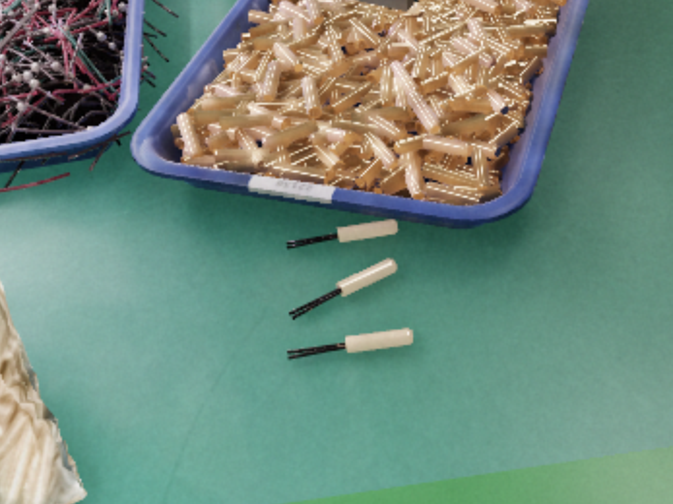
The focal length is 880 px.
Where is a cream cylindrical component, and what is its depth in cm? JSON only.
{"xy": [390, 336], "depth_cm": 30.2}
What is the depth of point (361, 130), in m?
0.355
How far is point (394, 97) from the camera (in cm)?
36.9
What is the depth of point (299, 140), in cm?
36.5
